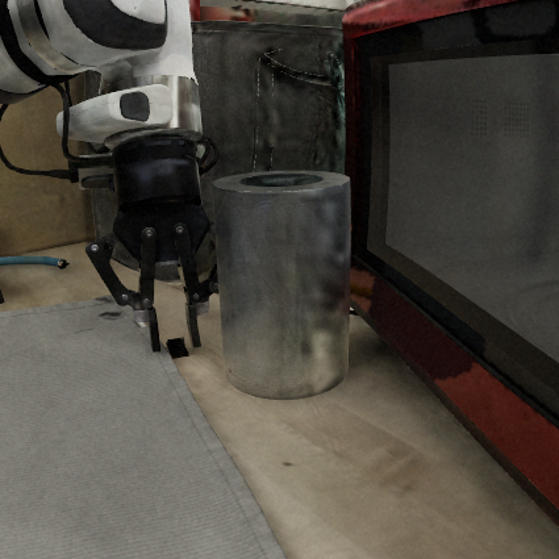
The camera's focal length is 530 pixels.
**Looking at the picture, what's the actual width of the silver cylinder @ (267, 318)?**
~94 mm

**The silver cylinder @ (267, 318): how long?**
~174 mm

